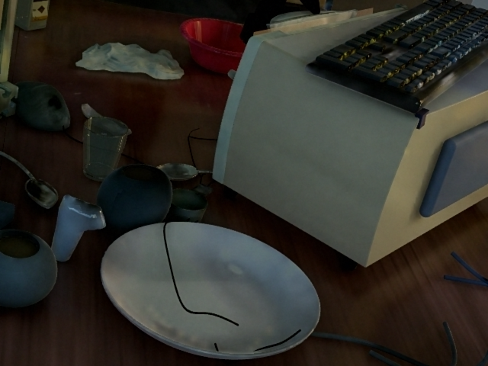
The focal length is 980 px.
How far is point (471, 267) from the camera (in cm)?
116.9
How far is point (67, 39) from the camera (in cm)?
151.2
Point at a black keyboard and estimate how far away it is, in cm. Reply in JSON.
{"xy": [423, 38], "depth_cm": 116.8}
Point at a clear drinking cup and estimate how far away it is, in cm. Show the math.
Pixel: (102, 152)
Opposite edges: (93, 179), (108, 117)
Size in the image = sqrt((108 - 93)^2 + (179 - 117)^2) = 64 px
Physical size: about 7.6 cm
Distance = focal length * physical size / size in the image = 980 * 7.6 / 64 = 116.4 cm
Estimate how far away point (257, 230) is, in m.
1.13
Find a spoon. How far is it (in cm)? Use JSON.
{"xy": [43, 194], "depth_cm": 108.8}
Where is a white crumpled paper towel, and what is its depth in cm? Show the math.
Pixel: (131, 62)
Opposite edges: (82, 53), (179, 65)
Size in the image = sqrt((179 - 82)^2 + (65 - 53)^2) = 98 px
Physical size: about 14.8 cm
Distance = focal length * physical size / size in the image = 980 * 14.8 / 98 = 148.0 cm
